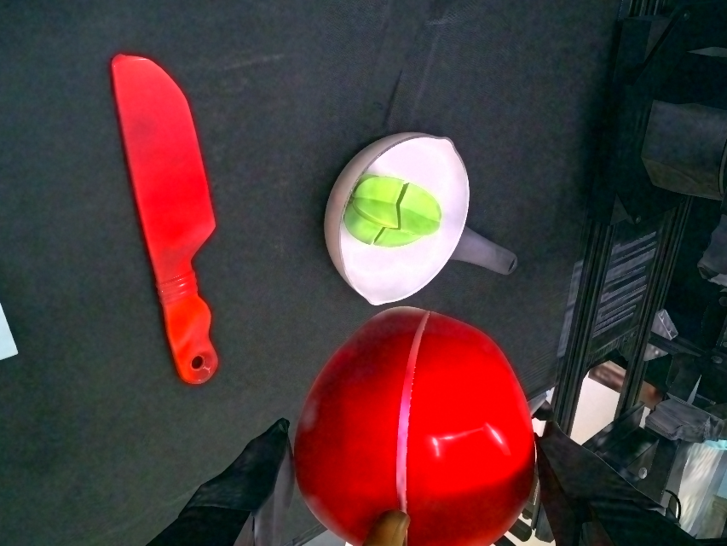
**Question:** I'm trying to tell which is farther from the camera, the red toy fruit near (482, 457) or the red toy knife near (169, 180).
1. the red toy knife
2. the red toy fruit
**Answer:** 1.

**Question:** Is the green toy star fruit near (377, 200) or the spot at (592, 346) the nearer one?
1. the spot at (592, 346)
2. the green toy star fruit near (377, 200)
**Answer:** 2.

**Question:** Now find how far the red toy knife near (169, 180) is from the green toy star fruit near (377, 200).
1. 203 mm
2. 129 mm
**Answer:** 2.

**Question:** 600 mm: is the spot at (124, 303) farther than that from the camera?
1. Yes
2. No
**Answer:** 2.

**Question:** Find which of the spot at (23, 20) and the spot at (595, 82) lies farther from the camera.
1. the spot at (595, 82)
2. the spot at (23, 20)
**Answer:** 1.

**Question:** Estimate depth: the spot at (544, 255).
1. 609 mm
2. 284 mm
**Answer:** 1.

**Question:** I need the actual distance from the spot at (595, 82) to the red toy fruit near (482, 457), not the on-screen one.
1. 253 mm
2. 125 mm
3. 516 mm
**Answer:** 3.

